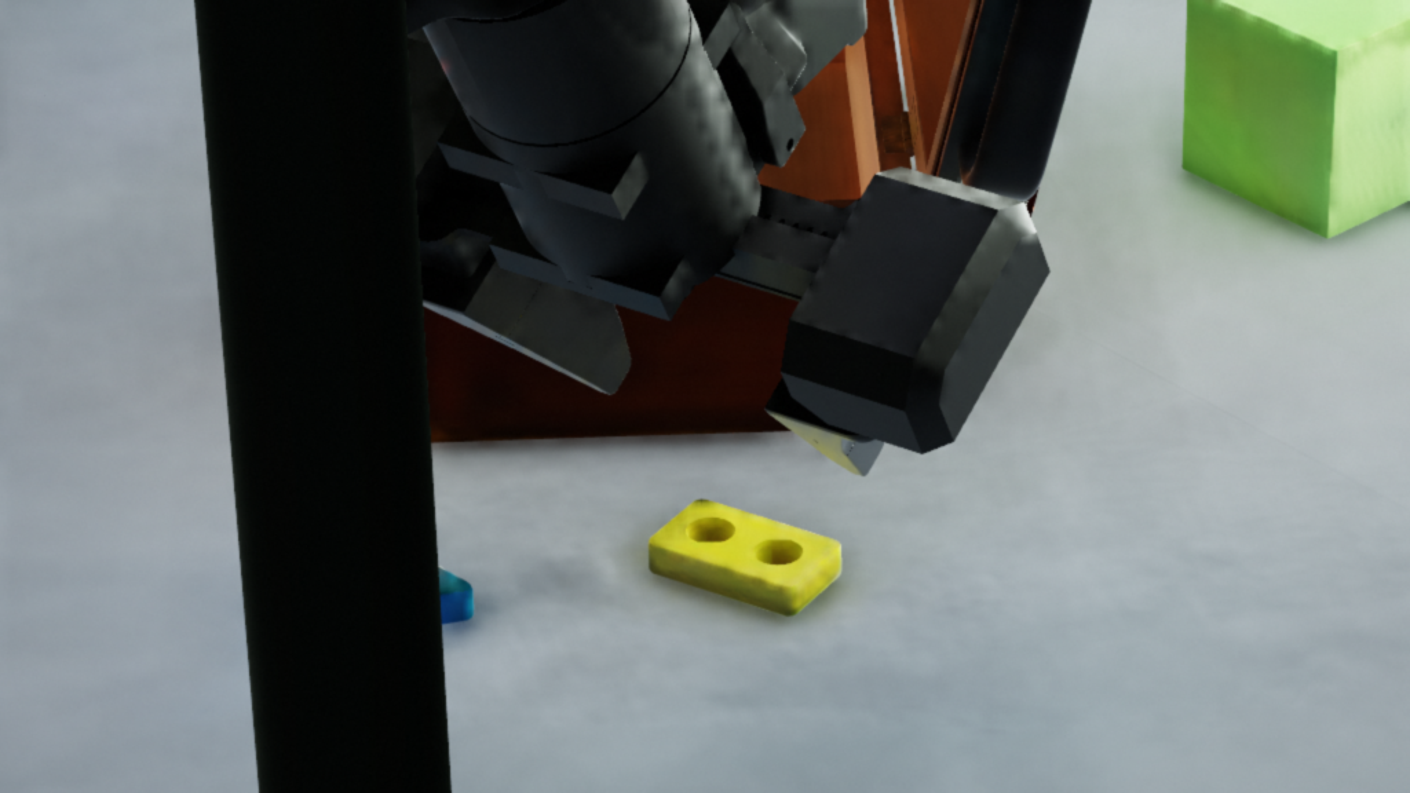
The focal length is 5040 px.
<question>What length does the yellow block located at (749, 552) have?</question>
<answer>0.05m.</answer>
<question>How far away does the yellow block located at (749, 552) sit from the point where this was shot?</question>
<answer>1.29m.</answer>
